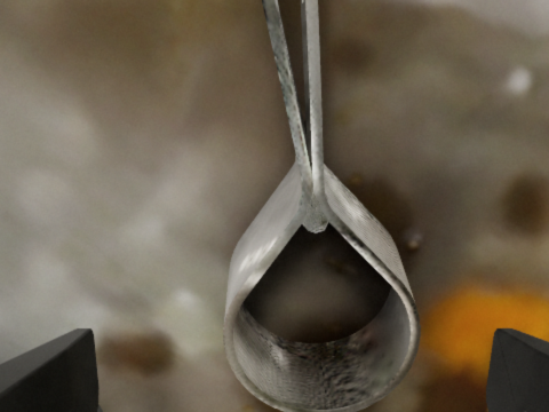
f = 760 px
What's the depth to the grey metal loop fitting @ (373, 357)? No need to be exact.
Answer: Somewhere near 16 cm.
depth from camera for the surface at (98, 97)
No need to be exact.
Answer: Depth: 15 cm.
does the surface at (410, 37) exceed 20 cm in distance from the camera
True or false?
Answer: false
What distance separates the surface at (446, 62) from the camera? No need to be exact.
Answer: Approximately 15 cm.
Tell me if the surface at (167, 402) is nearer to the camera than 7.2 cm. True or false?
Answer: false
